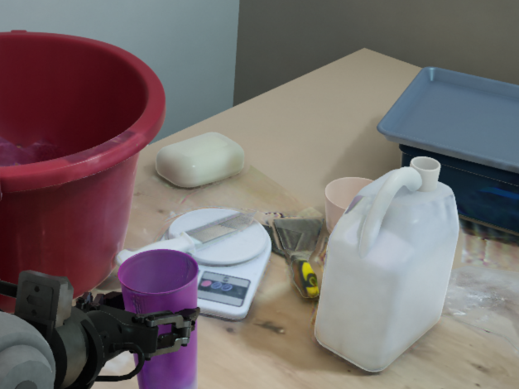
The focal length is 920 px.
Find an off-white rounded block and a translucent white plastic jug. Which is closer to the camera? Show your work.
Off-white rounded block: at (216, 161), depth ≈ 152.3 cm
Translucent white plastic jug: at (376, 235), depth ≈ 107.7 cm
Compare the depths: 107.7 < 152.3
Closer: translucent white plastic jug
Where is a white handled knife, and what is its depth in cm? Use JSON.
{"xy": [183, 244], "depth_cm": 129.2}
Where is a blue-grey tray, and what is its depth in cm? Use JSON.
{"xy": [443, 97], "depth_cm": 158.8}
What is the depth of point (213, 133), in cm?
158.5
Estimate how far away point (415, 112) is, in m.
1.535
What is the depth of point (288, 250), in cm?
137.3
